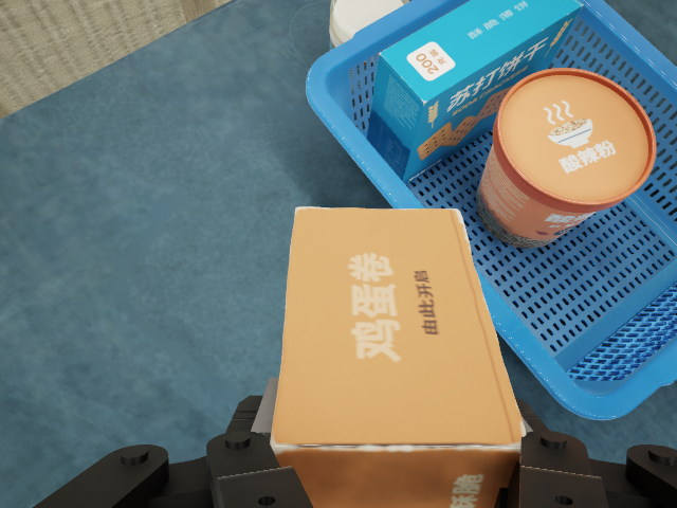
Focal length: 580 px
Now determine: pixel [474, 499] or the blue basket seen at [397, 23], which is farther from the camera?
The blue basket seen at [397, 23].
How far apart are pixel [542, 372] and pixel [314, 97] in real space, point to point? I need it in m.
Roughly 0.265 m.
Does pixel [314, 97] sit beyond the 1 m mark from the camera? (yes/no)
No.
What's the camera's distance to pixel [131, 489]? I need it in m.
Roughly 0.096 m.
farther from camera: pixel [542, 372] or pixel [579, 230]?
Pixel [579, 230].
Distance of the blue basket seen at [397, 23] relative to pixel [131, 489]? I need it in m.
Roughly 0.465 m.
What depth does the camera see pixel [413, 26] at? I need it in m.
Roughly 0.499 m.
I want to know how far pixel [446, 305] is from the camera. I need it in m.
Roughly 0.146 m.
